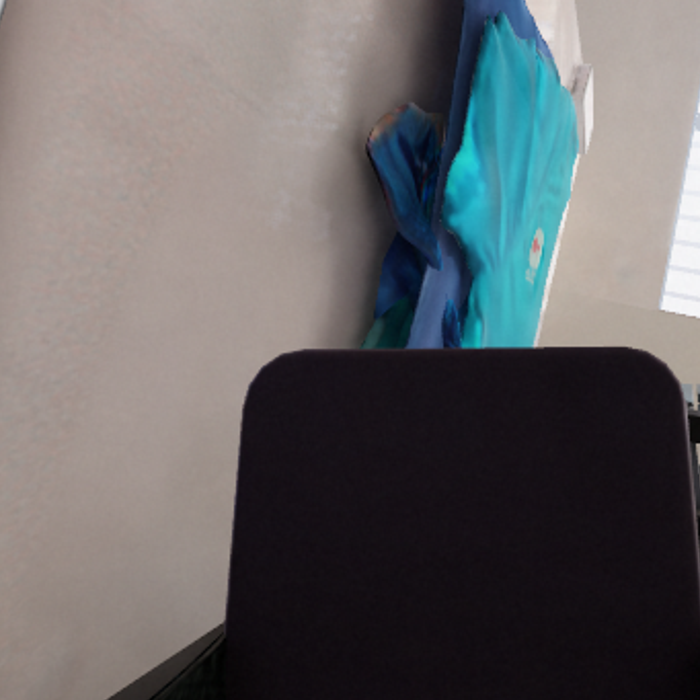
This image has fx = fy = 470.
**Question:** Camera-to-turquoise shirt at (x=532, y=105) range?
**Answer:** 27.8 cm.

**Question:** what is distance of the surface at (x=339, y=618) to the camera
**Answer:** 8.7 cm.

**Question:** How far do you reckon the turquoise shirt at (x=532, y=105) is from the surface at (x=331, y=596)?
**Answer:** 31.6 cm.

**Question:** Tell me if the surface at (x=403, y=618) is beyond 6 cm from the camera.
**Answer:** Yes.

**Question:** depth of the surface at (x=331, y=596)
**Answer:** 8.8 cm.

